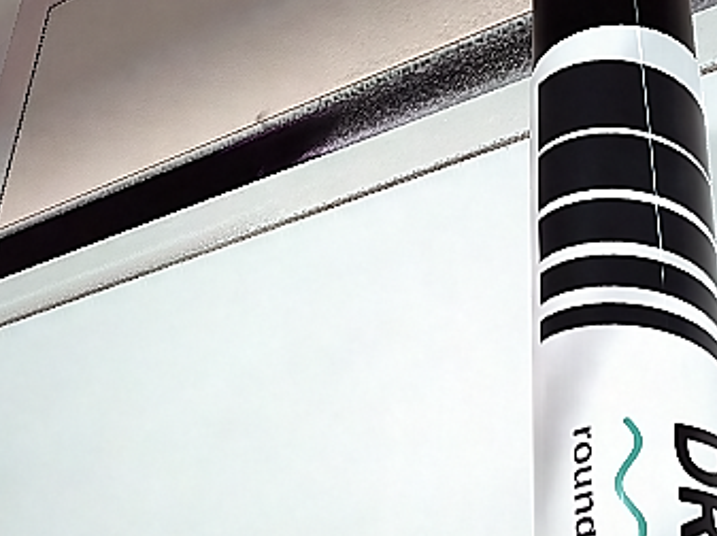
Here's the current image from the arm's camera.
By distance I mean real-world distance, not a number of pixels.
Between the point at 647,273 and the point at 609,509, what's the distance? -> roughly 0.8 inches
What is the distance between the camera and the point at 1,141? -> roughly 13.7 inches
how far away is the point at 647,273 from the camera in this shot -> roughly 3.7 inches
Find the depth of the point at 609,509. -> roughly 3.3 inches
